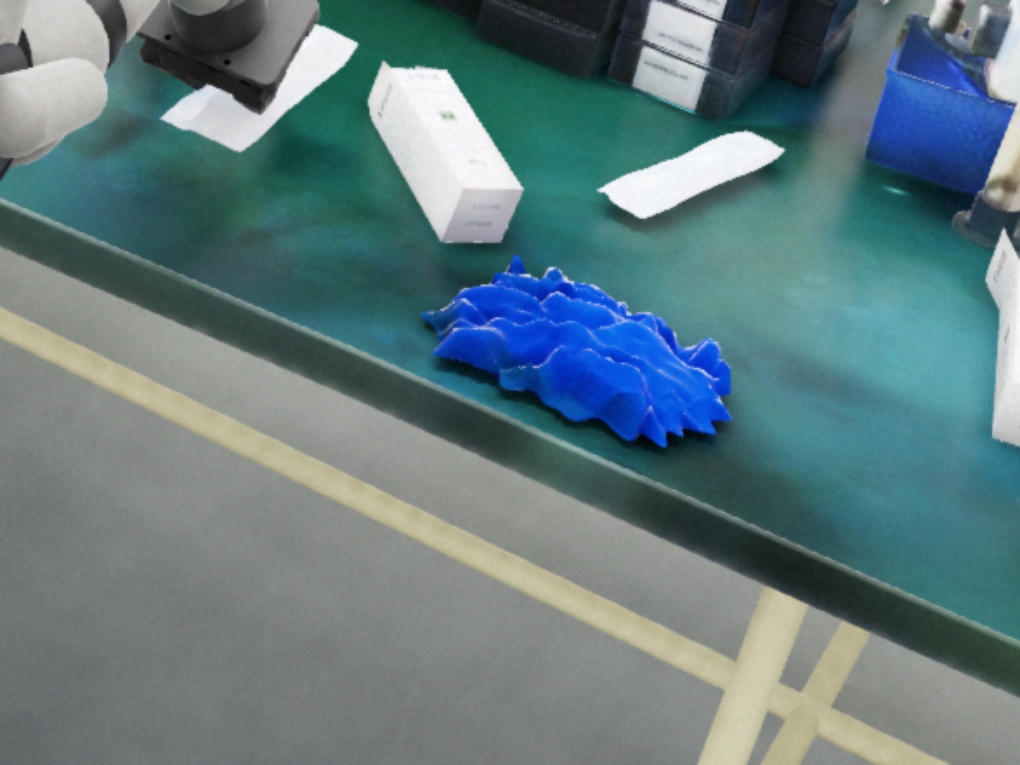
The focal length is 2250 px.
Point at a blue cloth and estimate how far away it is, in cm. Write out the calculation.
Pixel: (535, 330)
Opposite edges: (458, 294), (729, 419)
Span in the image = √((729 - 458)² + (419 - 294)²) = 298 px
Real span ≈ 17.8 cm
Depth = focal length · real span / span in the image = 2250 · 17.8 / 298 = 134.4 cm
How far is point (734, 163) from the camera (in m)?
1.585
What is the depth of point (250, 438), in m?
2.170
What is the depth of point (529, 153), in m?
1.593
